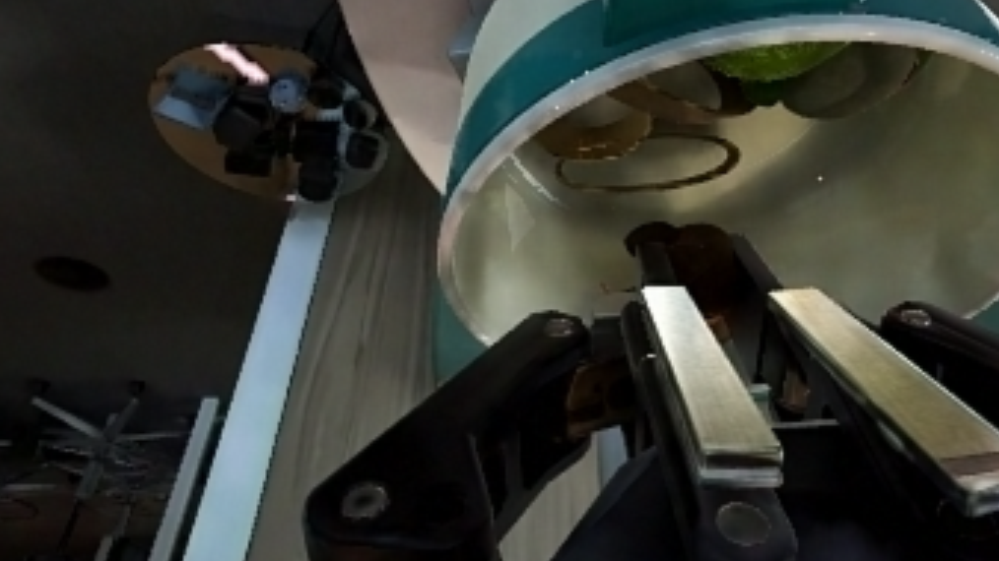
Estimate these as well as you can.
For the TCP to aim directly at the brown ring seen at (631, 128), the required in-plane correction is 1.5 cm to the left and 3.6 cm up.
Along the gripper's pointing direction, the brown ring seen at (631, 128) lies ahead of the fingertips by 1.1 cm.
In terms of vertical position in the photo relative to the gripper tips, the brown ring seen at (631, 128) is further up.
